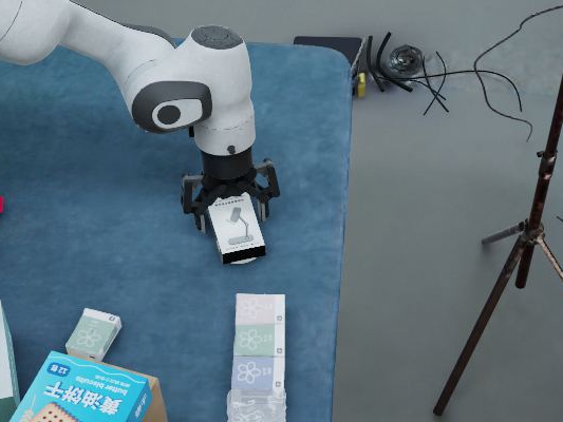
**Determine the distance from the tripod stand at (x=536, y=227) to the long tissue multipack at (x=261, y=337). Give it in feet. Format: JSON**
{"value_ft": 2.5}

**Out of point (x=142, y=50) and the tripod stand at (x=536, y=227), which is closer in? Format: JSON**
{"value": "point (x=142, y=50)"}

**Seen from the camera, which is farther off, point (x=562, y=275) or the long tissue multipack at (x=261, y=337)? Format: JSON**
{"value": "point (x=562, y=275)"}

**Range to point (x=130, y=102)? Give it in feet. Format: JSON**
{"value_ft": 6.0}

**Estimate the distance that separates point (x=562, y=275) and point (x=243, y=319). Give it in feet. Format: JSON**
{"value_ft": 2.8}

**Tell me the distance between point (x=130, y=102) and point (x=51, y=19). Give it in feet. Format: JSON**
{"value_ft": 0.6}

**what is distance of point (x=150, y=118) to the camera
Give it in feet. Format: JSON**
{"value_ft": 6.0}

**What is the depth value of point (x=243, y=319)? Give it in feet. Format: JSON**
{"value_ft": 6.2}

